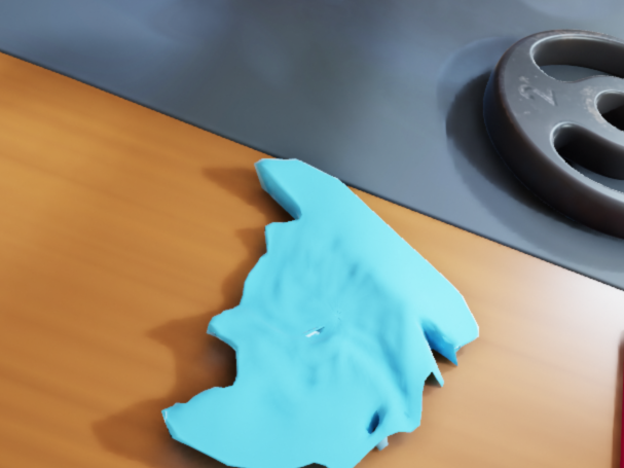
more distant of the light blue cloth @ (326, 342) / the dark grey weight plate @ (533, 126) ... the dark grey weight plate
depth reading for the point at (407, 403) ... 12.2 inches
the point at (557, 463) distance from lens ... 12.4 inches
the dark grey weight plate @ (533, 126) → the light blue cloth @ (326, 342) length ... 6.7 inches
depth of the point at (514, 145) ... 15.9 inches
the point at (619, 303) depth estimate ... 14.8 inches
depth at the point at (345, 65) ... 17.3 inches
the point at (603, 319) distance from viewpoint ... 14.5 inches
